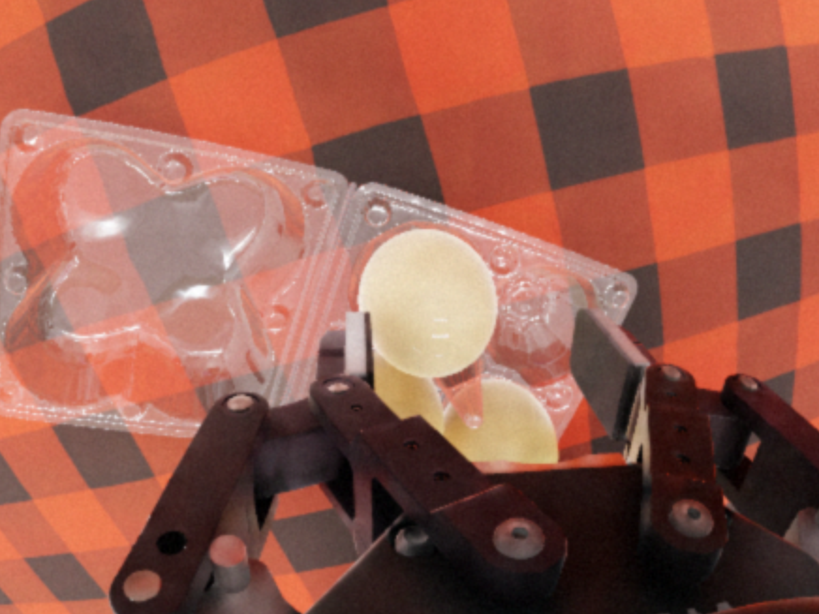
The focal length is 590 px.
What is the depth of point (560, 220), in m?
0.22
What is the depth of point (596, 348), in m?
0.15
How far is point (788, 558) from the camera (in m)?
0.07
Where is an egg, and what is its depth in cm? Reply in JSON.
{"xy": [419, 329], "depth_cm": 16.1}
